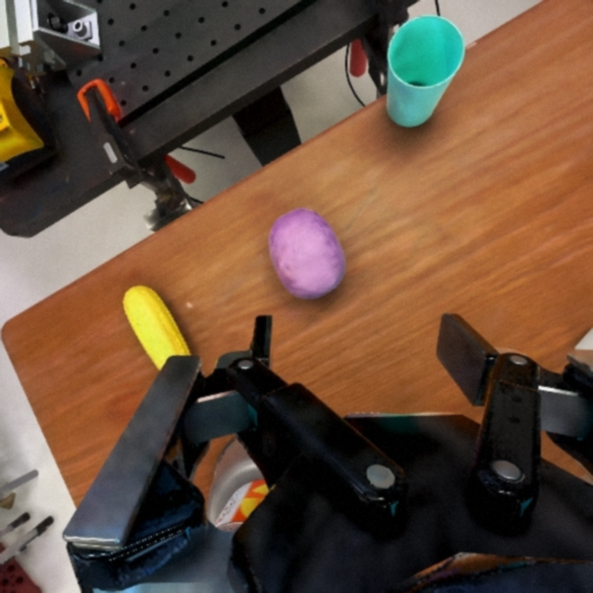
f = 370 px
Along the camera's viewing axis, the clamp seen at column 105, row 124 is 32.8 cm out.
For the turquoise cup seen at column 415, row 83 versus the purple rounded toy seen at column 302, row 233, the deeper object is the turquoise cup.
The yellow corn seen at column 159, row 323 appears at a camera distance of 31.0 cm.
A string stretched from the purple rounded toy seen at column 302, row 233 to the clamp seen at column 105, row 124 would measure 21.3 cm.
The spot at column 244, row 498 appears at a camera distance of 24.7 cm.
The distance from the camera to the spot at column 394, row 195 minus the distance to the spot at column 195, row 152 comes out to -83.8 cm.
